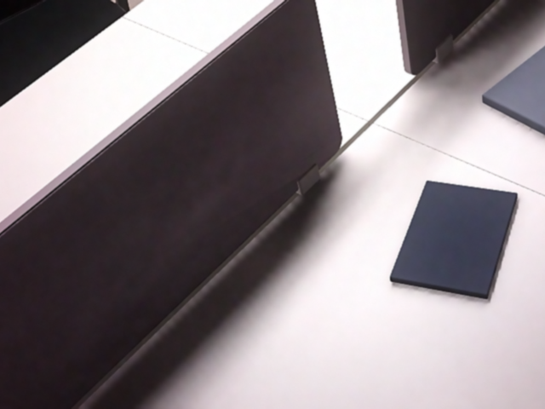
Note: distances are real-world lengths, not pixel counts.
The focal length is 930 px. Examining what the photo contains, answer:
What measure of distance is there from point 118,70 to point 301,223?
24.67 inches

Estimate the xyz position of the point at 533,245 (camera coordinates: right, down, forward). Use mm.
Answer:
(398, 63, 1407)

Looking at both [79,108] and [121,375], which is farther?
[79,108]

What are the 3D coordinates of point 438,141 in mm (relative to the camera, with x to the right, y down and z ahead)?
(289, -110, 1604)

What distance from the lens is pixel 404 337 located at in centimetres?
134.0

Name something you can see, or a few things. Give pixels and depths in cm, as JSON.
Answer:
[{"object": "notebook", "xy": [430, 255], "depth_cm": 142.0}]

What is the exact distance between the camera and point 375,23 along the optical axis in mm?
1872

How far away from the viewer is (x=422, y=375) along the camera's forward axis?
4.237 ft

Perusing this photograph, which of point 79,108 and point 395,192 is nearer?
point 395,192

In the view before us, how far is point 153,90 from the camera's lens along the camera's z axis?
1.86 metres

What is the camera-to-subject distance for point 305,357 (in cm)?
135.2

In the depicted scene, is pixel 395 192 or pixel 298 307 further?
pixel 395 192

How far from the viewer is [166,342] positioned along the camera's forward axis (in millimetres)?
1422

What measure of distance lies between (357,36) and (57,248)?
34.54 inches

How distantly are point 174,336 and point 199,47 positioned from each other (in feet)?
2.41

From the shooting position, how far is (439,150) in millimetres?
1588

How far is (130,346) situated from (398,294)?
0.41 meters

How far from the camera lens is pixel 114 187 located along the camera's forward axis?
1.25 meters
